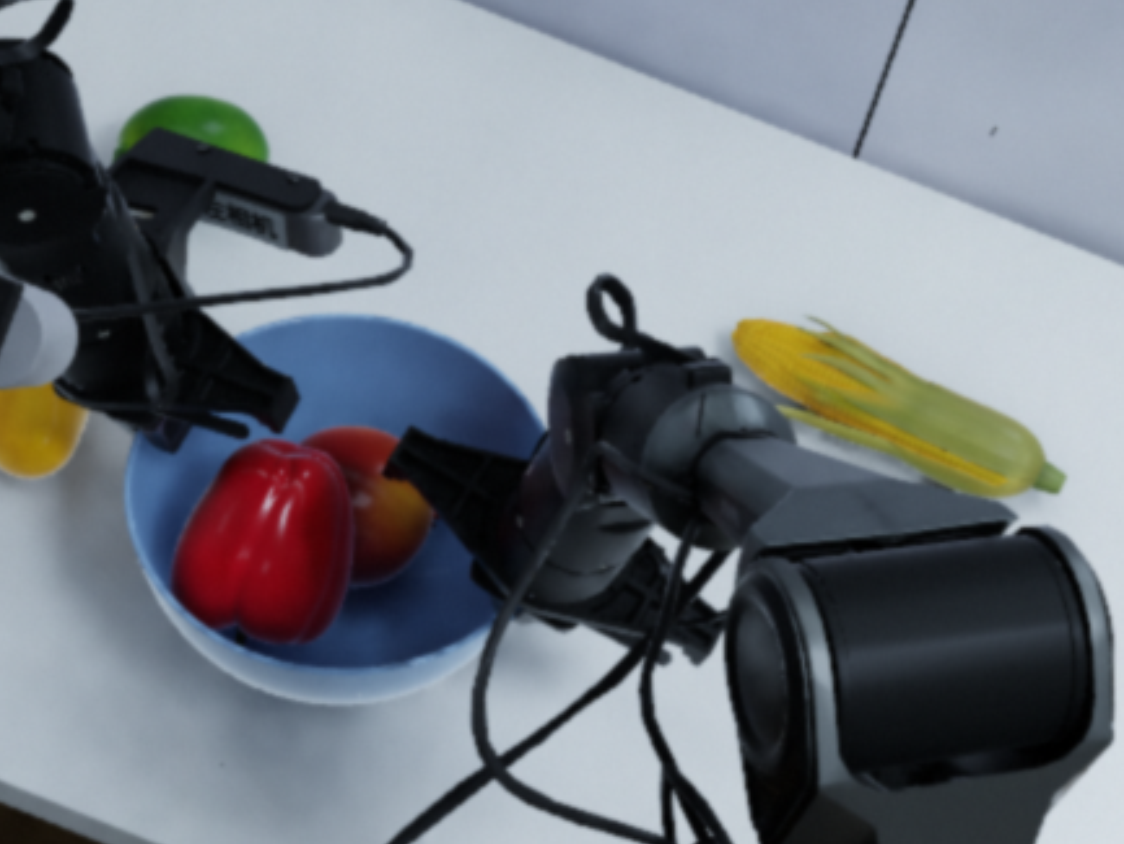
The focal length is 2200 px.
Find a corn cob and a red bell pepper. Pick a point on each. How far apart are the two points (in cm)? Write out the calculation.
Corn cob: pixel (974, 445), depth ≈ 121.0 cm
Red bell pepper: pixel (279, 559), depth ≈ 97.9 cm
Offset in the image plane ≈ 32.7 cm
Depth offset = 121.0 - 97.9 = 23.1 cm
Straight-line distance = sqrt(offset in the image plane^2 + depth offset^2) = sqrt(32.7^2 + 23.1^2) = 40.0 cm
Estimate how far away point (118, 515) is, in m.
1.111
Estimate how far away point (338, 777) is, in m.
1.056
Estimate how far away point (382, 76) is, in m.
1.324
